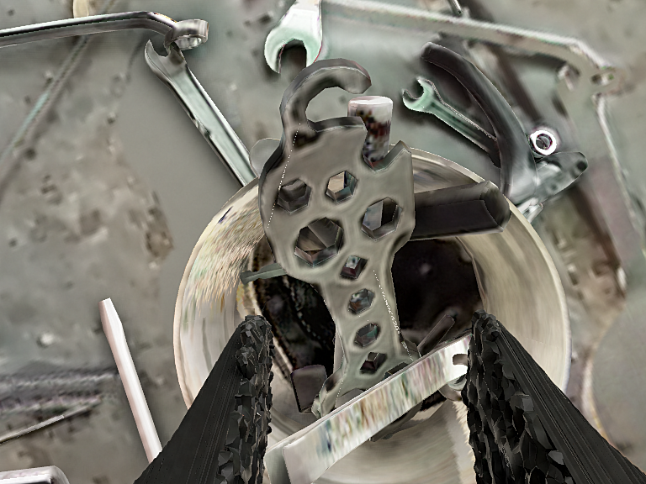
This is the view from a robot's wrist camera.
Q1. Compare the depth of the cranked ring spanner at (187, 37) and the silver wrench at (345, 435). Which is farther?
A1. cranked ring spanner

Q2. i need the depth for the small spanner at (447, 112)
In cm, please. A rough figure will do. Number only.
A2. 34

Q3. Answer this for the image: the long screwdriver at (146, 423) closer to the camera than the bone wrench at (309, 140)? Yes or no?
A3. no

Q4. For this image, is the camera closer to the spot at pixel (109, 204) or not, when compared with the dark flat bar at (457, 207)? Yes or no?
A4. no

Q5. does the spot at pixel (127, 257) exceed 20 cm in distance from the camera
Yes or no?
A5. yes

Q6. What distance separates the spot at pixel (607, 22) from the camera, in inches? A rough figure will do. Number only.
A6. 14

